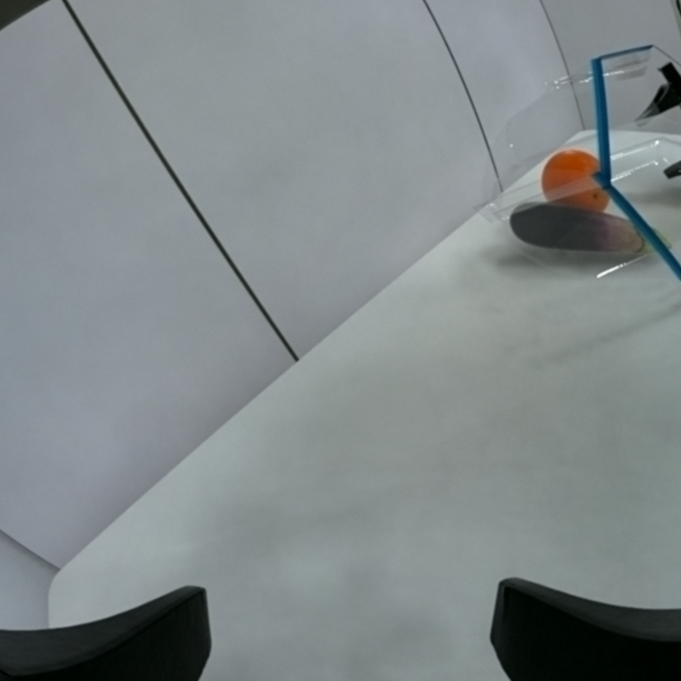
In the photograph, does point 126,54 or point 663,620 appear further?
point 126,54

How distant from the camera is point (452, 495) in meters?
0.208

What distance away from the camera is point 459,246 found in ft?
1.417

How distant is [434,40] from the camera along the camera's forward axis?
379mm

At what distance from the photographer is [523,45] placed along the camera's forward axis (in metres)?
0.467

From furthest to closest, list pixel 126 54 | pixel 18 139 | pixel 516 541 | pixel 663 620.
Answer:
pixel 126 54 > pixel 18 139 > pixel 516 541 > pixel 663 620

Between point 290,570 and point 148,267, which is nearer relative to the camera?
point 290,570

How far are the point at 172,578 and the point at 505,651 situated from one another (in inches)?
10.75

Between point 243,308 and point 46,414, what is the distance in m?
0.229

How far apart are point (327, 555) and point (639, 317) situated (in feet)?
0.956

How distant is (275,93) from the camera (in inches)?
12.34

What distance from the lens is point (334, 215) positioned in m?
0.387

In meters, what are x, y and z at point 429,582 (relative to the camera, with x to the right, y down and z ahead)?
(0.050, 0.131, 0.171)

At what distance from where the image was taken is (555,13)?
1.571ft

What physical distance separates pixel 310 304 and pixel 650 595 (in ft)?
1.263

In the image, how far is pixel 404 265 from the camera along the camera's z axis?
45.6cm

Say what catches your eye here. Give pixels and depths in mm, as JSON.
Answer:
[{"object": "clear zip bag", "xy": [607, 171], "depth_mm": 181}]

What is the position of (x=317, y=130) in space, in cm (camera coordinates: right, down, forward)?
(-2.2, -22.0, 34.8)
